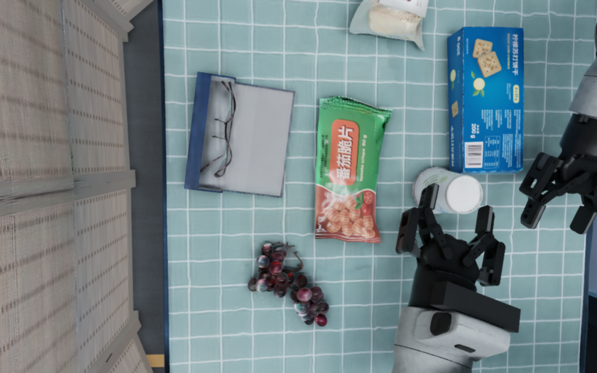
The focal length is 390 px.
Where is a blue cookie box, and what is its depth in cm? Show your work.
Position in the image: (477, 132)
Edge pixels: (485, 26), (485, 174)
Size in pixels = 174 − 26 = 148 px
Actual size ≈ 21.0 cm
Distance from the camera = focal length × actual size ÷ size in pixels = 390 × 21.0 ÷ 148 = 55.3 cm
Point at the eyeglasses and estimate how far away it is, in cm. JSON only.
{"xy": [220, 172], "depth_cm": 55.7}
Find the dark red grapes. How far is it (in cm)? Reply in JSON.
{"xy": [306, 302], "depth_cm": 54.0}
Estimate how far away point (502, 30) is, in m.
0.551
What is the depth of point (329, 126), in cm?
55.5
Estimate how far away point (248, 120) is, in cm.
56.1
